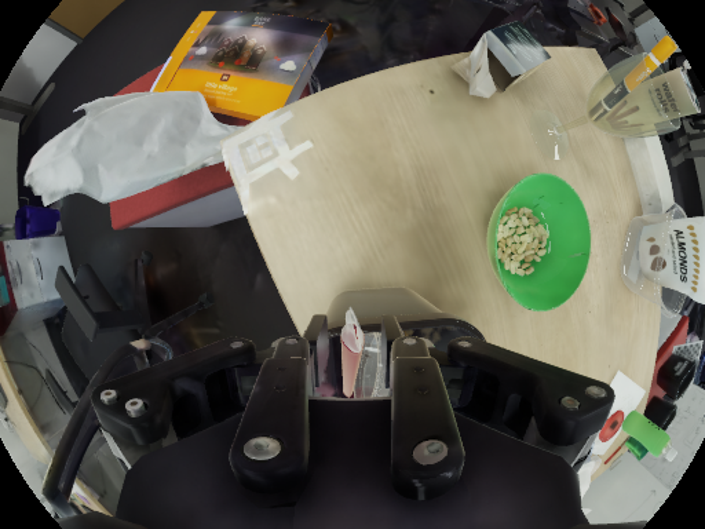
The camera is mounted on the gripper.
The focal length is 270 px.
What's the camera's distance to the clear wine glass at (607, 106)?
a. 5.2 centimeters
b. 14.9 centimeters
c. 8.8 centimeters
b. 14.9 centimeters
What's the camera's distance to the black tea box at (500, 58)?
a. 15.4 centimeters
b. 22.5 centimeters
b. 22.5 centimeters
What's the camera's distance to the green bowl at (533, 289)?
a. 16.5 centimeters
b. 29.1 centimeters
b. 29.1 centimeters
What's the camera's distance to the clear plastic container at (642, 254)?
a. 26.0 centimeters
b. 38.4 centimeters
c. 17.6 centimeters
a. 26.0 centimeters
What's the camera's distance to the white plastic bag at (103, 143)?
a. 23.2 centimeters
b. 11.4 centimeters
a. 23.2 centimeters
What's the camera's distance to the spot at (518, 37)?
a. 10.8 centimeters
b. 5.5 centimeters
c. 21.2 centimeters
c. 21.2 centimeters
